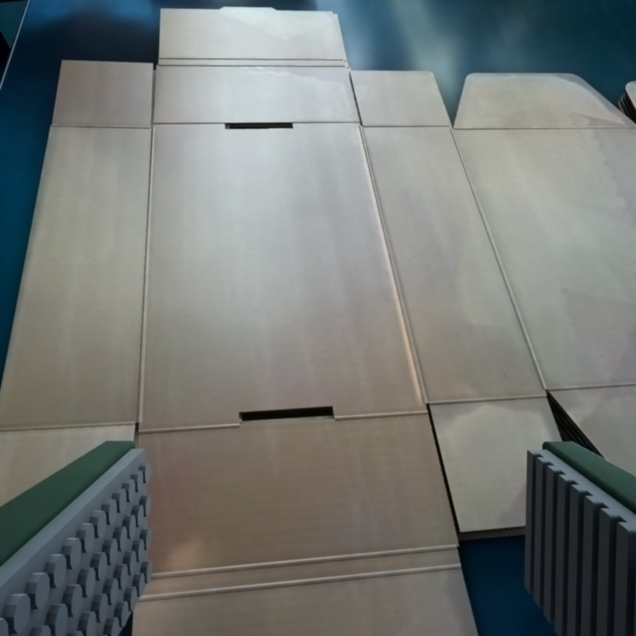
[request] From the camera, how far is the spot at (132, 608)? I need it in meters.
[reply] Around 0.09 meters
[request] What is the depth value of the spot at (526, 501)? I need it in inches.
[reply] Around 4 inches
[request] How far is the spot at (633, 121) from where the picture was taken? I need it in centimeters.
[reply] Around 37 centimeters
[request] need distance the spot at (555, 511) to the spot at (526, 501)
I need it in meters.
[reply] Around 0.01 meters
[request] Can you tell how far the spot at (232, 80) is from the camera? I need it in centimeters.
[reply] Around 36 centimeters
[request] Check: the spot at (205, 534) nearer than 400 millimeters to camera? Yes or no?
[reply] Yes
